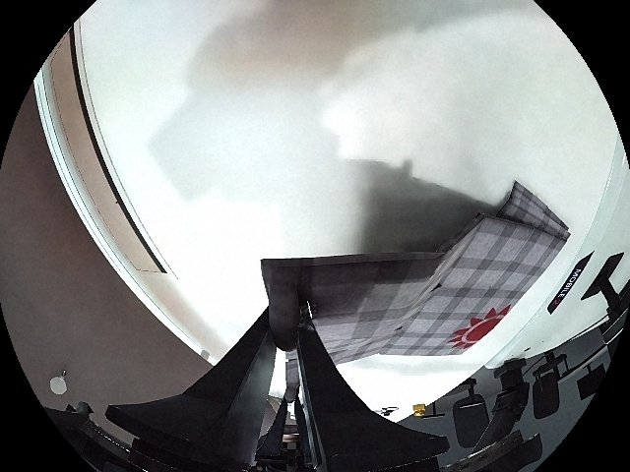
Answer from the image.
Prompt: Of pixel (421, 114) and the flat pinkish-brown rectangle at pixel (94, 177), which one is farther from the camera?
Response: flat pinkish-brown rectangle at pixel (94, 177)

Prompt: camera distance: pixel (143, 116) less than pixel (167, 43)? Write 1 for yes and 0 for no.
Response: 0

Prompt: In terms of depth, which comes first from the camera: pixel (414, 91) or pixel (304, 145)?
Response: pixel (414, 91)

Prompt: If you stretched a string from pixel (144, 87) straight to pixel (304, 145), how long would it be in mm? Digits only.
Response: 149

Prompt: What distance is pixel (306, 174) from the camera at in mm? Digits only.
Response: 150

Prompt: I want to know how far pixel (144, 87) is from the camera. Give it in mm. Digits only.
Response: 113

